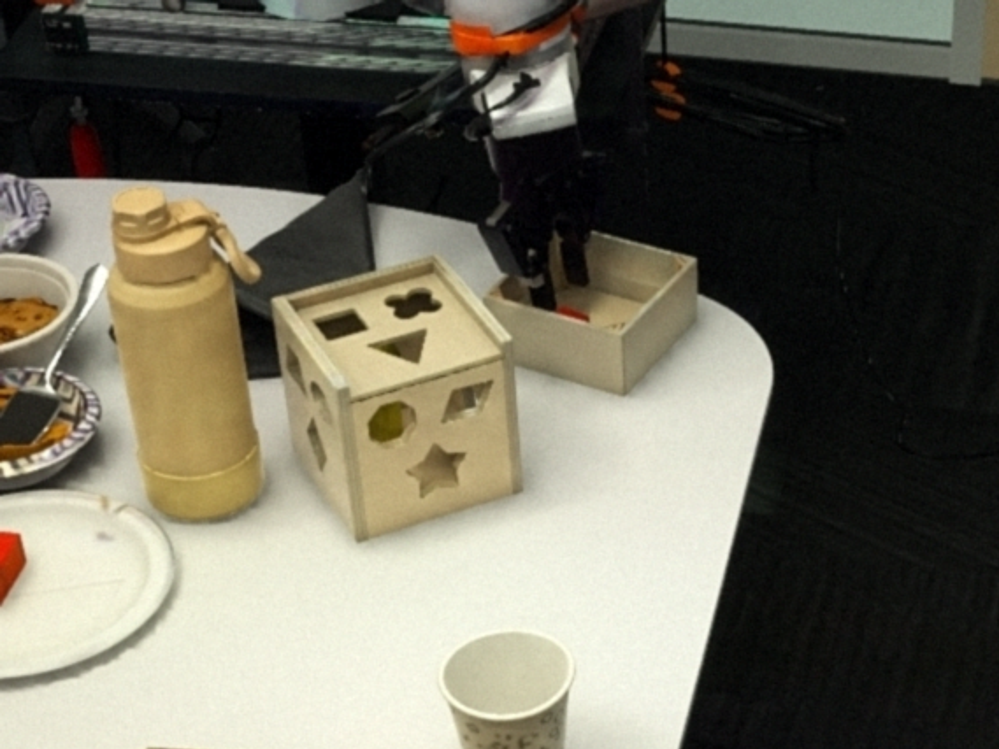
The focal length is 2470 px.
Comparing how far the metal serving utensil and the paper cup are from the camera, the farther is the metal serving utensil.
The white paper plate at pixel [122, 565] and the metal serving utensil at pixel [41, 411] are 0.19 m apart.
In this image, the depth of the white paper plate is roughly 1.85 m.
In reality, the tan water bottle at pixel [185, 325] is 0.09 m wide.
